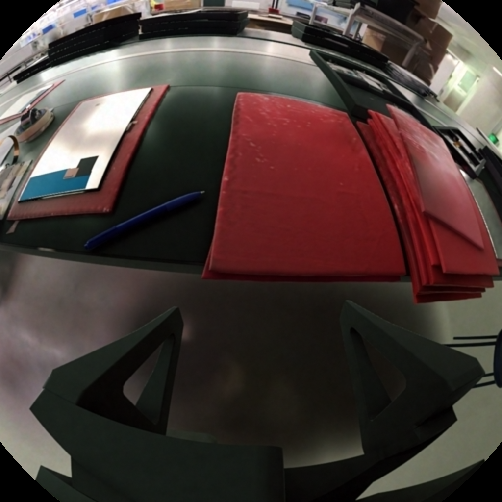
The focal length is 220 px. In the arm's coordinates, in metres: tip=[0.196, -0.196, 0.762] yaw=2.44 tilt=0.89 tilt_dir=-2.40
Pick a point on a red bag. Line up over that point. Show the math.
Red bag: pixel (283, 161)
Spot straight below the gripper: (228, 336)
Gap right in the picture ≈ 0.038 m
Gap up in the picture ≈ 0.167 m
Picture right, in the arm's axes = (cos(yaw), sin(yaw)) = (cos(2.44), sin(2.44)) = (-0.764, 0.645)
Picture up, in the arm's axes = (-sin(yaw), cos(yaw)) = (-0.645, -0.764)
Move = gap right · picture right + gap up · picture up = 0.038 · (-0.764, 0.645) + 0.167 · (-0.645, -0.764) = (-0.137, -0.103) m
Goal = tip + move = (0.196, -0.196) + (-0.137, -0.103) = (0.059, -0.299) m
Length of the move = √((-0.137)² + (-0.103)²) = 0.171 m
Lined up to begin with (within 0.02 m)? 0.171 ≥ 0.02, so no
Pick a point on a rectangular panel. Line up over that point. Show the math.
Rectangular panel: pixel (58, 175)
Spot straight below the gripper: (228, 336)
Gap right in the picture ≈ -0.248 m
Gap up in the picture ≈ 0.153 m
Picture right, in the arm's axes = (cos(yaw), sin(yaw)) = (cos(2.44), sin(2.44)) = (-0.764, 0.645)
Picture up, in the arm's axes = (-sin(yaw), cos(yaw)) = (-0.645, -0.764)
Move = gap right · picture right + gap up · picture up = -0.248 · (-0.764, 0.645) + 0.153 · (-0.645, -0.764) = (0.091, -0.277) m
Goal = tip + move = (0.196, -0.196) + (0.091, -0.277) = (0.287, -0.473) m
Length of the move = √(0.091² + (-0.277)²) = 0.292 m
Lined up to begin with (within 0.02 m)? 0.292 ≥ 0.02, so no
